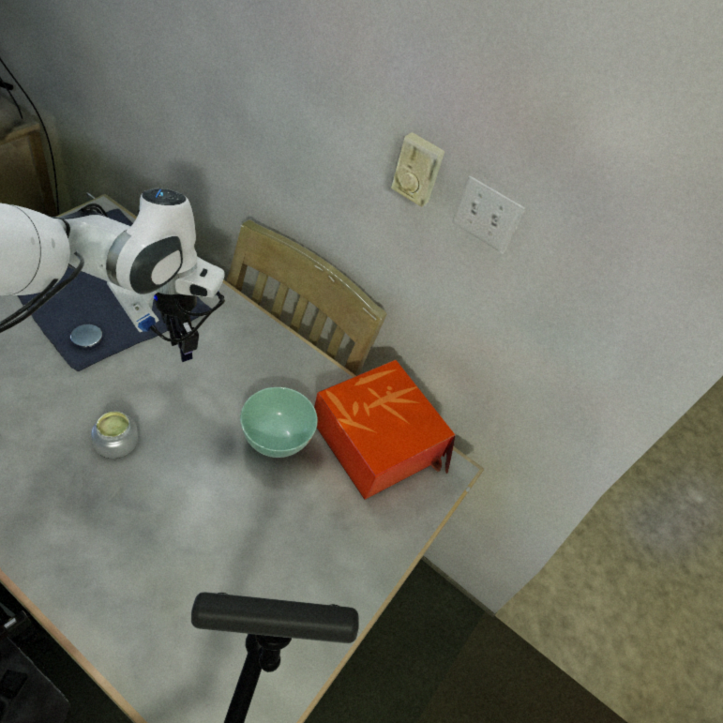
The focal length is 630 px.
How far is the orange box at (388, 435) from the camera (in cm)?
127.6
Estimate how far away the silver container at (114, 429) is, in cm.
118.1
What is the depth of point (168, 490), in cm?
117.8
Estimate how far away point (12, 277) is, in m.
0.72
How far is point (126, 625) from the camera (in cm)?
101.7
